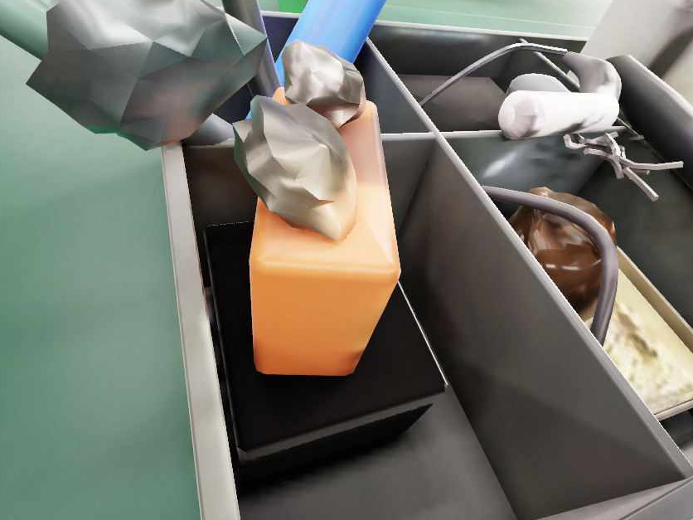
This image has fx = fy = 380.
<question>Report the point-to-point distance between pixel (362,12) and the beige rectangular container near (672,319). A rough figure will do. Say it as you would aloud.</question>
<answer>seventeen centimetres</answer>
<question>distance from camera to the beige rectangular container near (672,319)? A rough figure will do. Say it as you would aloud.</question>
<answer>fourteen centimetres</answer>
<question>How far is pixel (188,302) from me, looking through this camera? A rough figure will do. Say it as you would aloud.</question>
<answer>seven centimetres</answer>
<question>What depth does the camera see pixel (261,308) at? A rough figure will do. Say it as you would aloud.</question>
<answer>seven centimetres</answer>
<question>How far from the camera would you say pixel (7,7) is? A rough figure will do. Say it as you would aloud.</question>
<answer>seven centimetres</answer>
